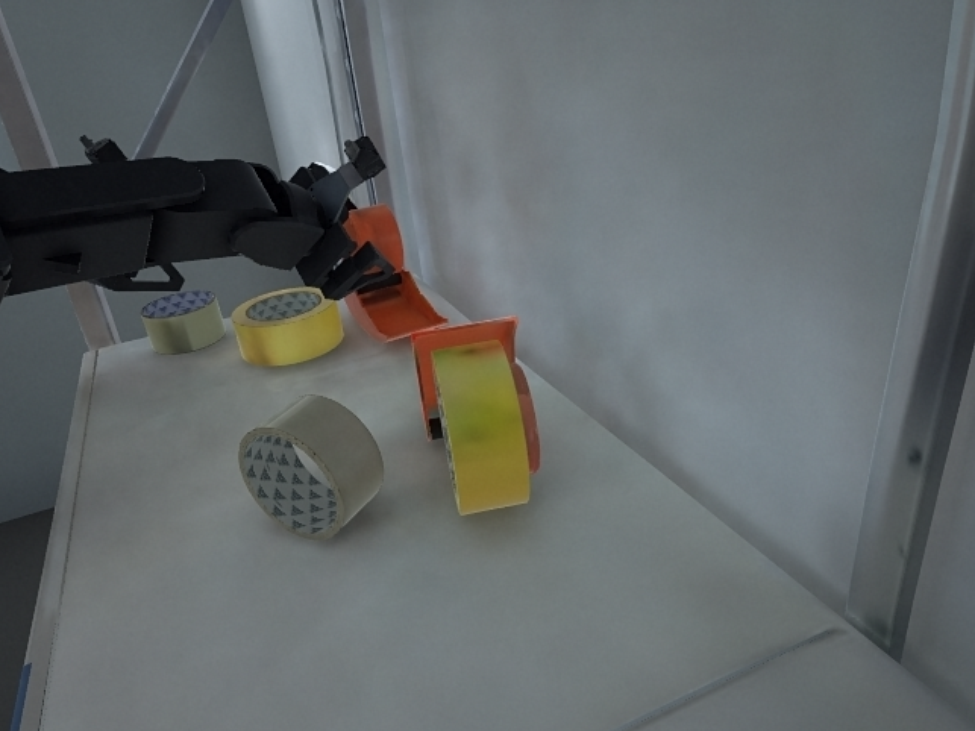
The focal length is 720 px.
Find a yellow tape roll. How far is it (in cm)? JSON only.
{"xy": [466, 393], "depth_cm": 43.4}
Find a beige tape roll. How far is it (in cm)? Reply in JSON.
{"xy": [261, 464], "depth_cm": 49.7}
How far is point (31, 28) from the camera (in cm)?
181.1
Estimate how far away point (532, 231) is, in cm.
64.7
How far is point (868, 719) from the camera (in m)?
0.327
